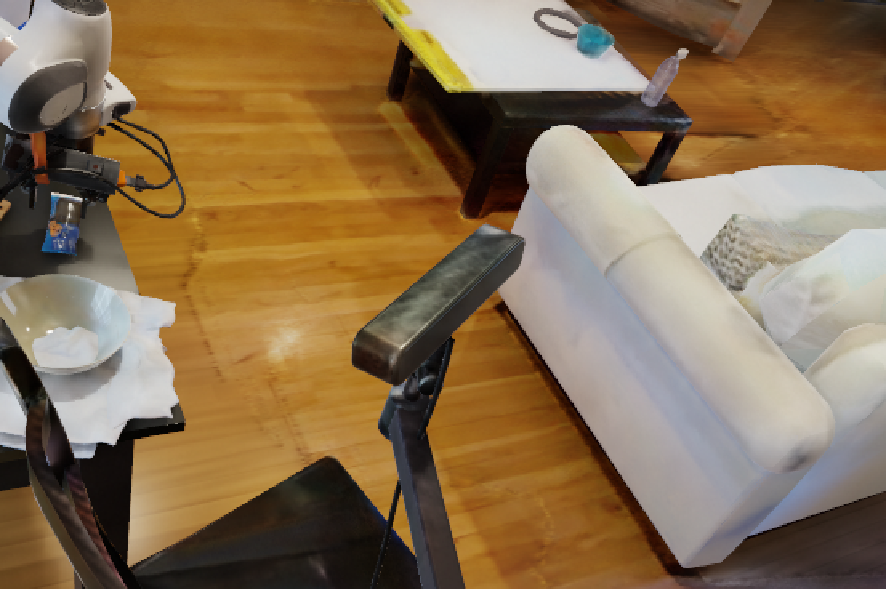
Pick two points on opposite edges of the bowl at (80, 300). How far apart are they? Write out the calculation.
Physical size: about 14.6 cm
Edge pixels: (25, 279), (103, 359)
Size in pixels = sqrt((103 - 25)^2 + (359 - 279)^2) = 112 px
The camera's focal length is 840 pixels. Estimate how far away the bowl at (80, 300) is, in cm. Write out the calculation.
Depth = focal length * physical size / size in pixels = 840 * 14.6 / 112 = 109.5 cm
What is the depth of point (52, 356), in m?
1.066
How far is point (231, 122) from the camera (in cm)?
291.4
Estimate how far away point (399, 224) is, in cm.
279.6
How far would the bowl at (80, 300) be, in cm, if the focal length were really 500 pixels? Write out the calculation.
Depth = focal length * physical size / size in pixels = 500 * 14.6 / 112 = 65.2 cm
